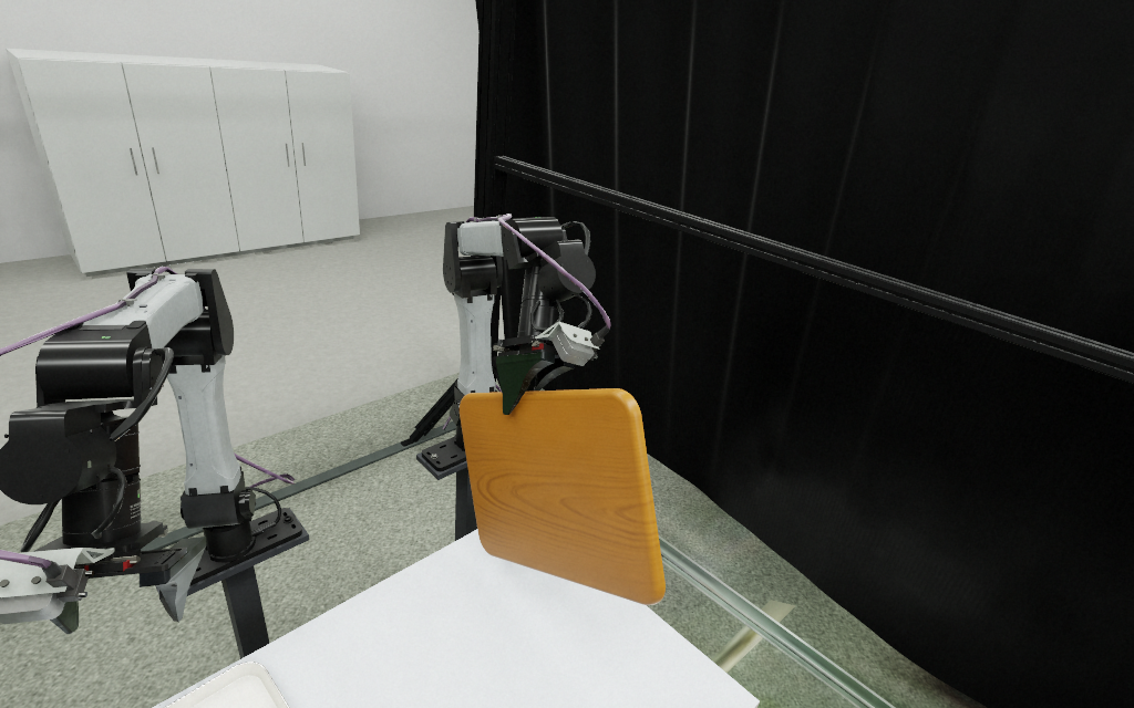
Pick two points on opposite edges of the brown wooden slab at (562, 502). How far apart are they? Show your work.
Physical size ~ 26.2 cm
Edges: (547, 390), (574, 582)
Size in pixels = sqrt((574 - 547)**2 + (582 - 390)**2) = 194 px
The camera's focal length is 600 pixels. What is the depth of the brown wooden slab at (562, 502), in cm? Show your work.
Distance = focal length * physical size / size in pixels = 600 * 26.2 / 194 = 81.0 cm
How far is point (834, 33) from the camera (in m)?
1.27
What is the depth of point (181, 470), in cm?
203.9
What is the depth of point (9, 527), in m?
1.76
